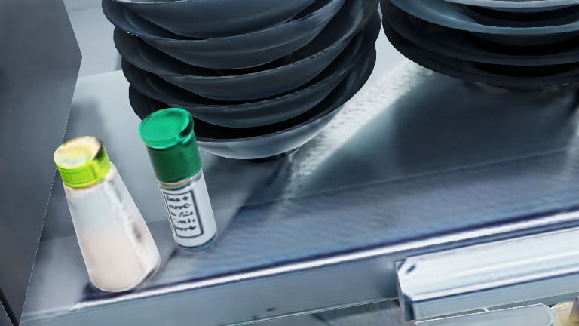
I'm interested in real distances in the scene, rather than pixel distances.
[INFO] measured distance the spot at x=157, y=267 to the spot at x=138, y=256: 19 millimeters
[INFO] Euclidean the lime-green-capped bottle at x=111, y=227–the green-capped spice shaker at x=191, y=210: 47 millimeters
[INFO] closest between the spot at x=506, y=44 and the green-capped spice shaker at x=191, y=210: the green-capped spice shaker at x=191, y=210
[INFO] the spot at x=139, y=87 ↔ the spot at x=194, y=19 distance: 69 millimeters
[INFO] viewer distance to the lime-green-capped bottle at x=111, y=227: 443 millimeters
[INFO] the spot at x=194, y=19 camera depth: 444 millimeters
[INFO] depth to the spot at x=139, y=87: 491 millimeters
